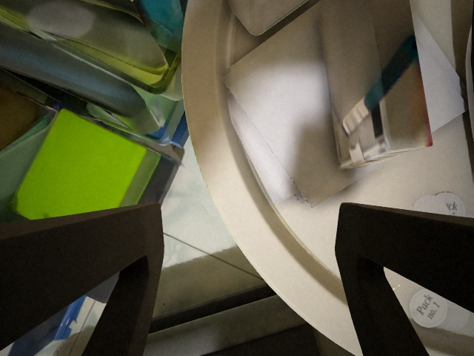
To aim straight at the white box near (387, 79), how far up or down in the gripper's own frame should the gripper travel (centimetres)? Answer in a sentence.
That's 2.9 centimetres up, gripper frame.

Which one's closer to my fingers, the point at (325, 139) or the translucent plastic bin near (167, 87)? Answer in a sentence.
It's the point at (325, 139).

how much do i slide the jaws over and up or down so they're lined up on the point at (94, 23)
Use centimetres. Answer in a sentence.
It needs 11.4 centimetres left and 6.1 centimetres up.

hmm, the white box near (387, 79)... left of my hand or right? Answer in a sentence.
For the white box near (387, 79), it's right.

How far forward until the jaws are level with the white box near (387, 79) (centimetres)? Tell me briefly.
The white box near (387, 79): 8.6 centimetres.

How far does the arm still need to advance before the fingertips are even with the point at (326, 176) (centimetres)? Tell me briefly.
Roughly 14.5 centimetres.

Sideways adjustment for the point at (326, 176) (centimetres)? Tell me briefly.
5.9 centimetres right, roughly.

